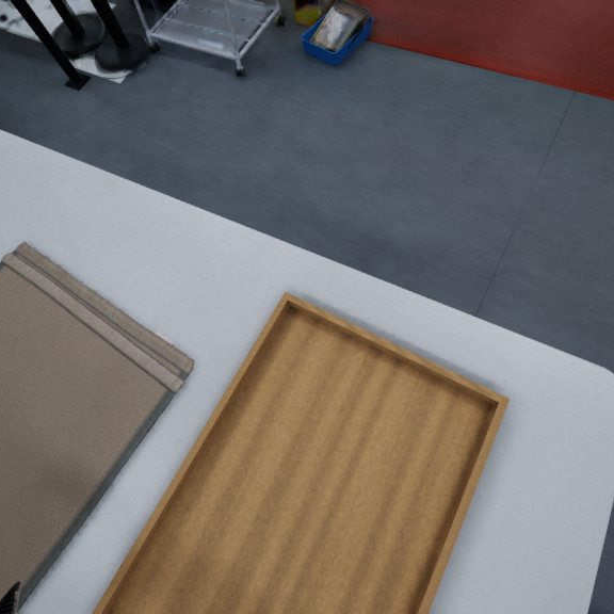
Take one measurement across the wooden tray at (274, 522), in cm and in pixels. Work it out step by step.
True span: about 24.5 cm
Edges: (199, 459), (428, 571)
Span in the image = sqrt((428 - 199)^2 + (571 - 459)^2) = 255 px
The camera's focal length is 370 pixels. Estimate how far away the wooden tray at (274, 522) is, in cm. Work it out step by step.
Depth = focal length * true span / span in the image = 370 * 24.5 / 255 = 35.5 cm
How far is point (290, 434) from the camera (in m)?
0.396
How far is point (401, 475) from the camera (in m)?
0.370
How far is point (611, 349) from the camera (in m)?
1.149
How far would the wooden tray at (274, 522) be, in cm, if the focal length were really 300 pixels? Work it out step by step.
Depth = focal length * true span / span in the image = 300 * 24.5 / 255 = 28.8 cm
